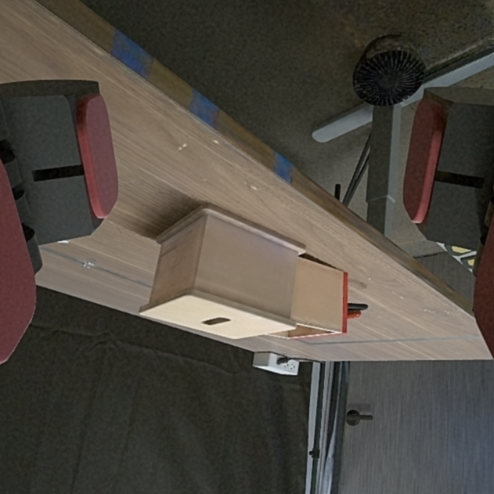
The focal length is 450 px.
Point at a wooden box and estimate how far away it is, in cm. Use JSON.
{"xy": [206, 254], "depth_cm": 50.3}
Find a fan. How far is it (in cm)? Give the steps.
Location: (399, 65)
Opposite edges: (353, 70), (425, 70)
Size in pixels = 425 - 353 = 72 px
Actual size: about 20.3 cm
Distance from the camera = focal length * actual size / size in pixels = 450 * 20.3 / 72 = 126.9 cm
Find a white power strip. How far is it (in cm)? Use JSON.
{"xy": [279, 360], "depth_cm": 137.9}
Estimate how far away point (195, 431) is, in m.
1.21
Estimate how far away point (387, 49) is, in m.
1.24
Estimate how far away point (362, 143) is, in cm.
174.6
